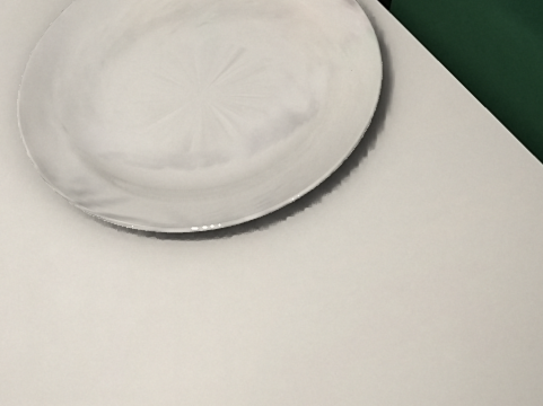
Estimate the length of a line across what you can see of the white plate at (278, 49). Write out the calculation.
True span ≈ 26.0 cm
Edges: (25, 147), (374, 31)
Span in the image = √((374 - 25)² + (147 - 31)²) = 368 px
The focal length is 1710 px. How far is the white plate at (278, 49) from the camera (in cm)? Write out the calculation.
Depth = focal length · true span / span in the image = 1710 · 26.0 / 368 = 120.8 cm
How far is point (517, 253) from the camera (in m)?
1.101
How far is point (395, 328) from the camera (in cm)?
108.0
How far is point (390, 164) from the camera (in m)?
1.164
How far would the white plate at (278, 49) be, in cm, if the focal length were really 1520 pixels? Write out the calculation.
Depth = focal length · true span / span in the image = 1520 · 26.0 / 368 = 107.4 cm
